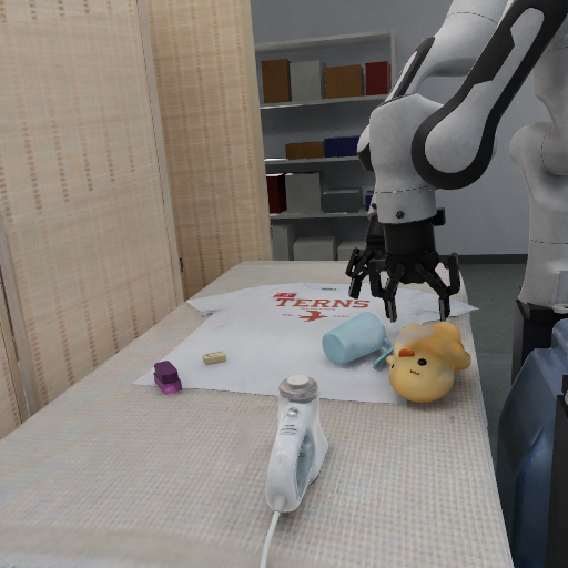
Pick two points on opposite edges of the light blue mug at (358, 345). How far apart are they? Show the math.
Physical size ~ 11.9 cm
Endpoints: (331, 361), (385, 330)
Size in pixels = sqrt((385 - 331)**2 + (361 - 330)**2) = 62 px
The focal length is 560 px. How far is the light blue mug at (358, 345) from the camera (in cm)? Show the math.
Depth = focal length * physical size / size in pixels = 560 * 11.9 / 62 = 107.5 cm
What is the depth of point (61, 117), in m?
1.20
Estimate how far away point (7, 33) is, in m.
1.08
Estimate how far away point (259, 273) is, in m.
1.75
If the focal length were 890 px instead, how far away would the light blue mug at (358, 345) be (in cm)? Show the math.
Depth = focal length * physical size / size in pixels = 890 * 11.9 / 62 = 170.8 cm
